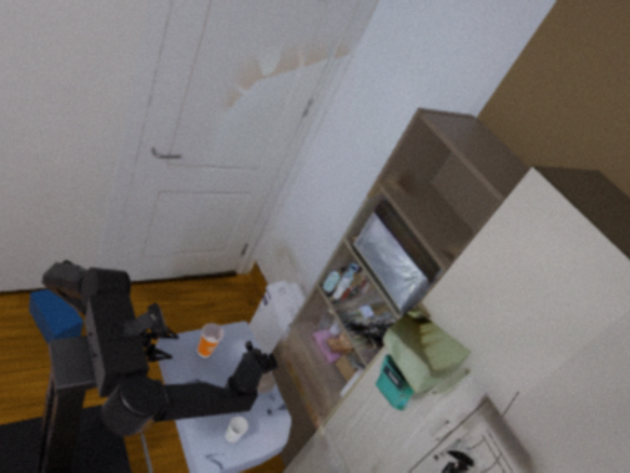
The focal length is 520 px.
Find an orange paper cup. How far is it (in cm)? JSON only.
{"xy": [204, 345], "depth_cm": 204.1}
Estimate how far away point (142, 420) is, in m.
1.30
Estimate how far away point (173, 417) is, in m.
1.40
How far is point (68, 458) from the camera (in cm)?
169.8
